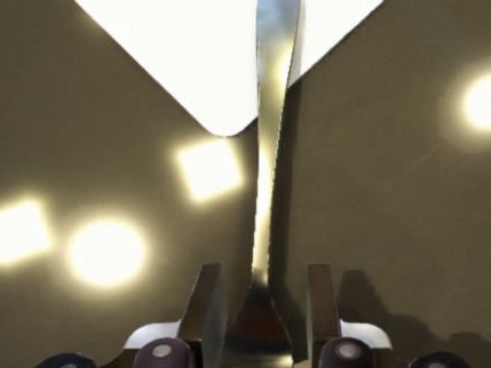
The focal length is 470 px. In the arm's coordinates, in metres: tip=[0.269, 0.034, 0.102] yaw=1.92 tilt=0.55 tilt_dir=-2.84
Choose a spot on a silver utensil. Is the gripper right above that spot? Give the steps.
Silver utensil: pixel (278, 24)
Where the gripper would land: (268, 287)
Gap right in the image ≈ 0.003 m
Gap up in the image ≈ 0.102 m
Image right, in the arm's axes = (cos(yaw), sin(yaw)) = (cos(1.92), sin(1.92)) = (-0.342, 0.940)
Image up, in the arm's axes = (-sin(yaw), cos(yaw)) = (-0.940, -0.342)
Move = gap right * image right + gap up * image up = 0.003 * (-0.342, 0.940) + 0.102 * (-0.940, -0.342) = (-0.097, -0.032) m
Goal = tip + move = (0.269, 0.034) + (-0.097, -0.032) = (0.172, 0.002) m
Length of the move = sqrt((-0.097)^2 + (-0.032)^2) = 0.102 m
Lined up (within 0.02 m)? 0.102 >= 0.02, so no
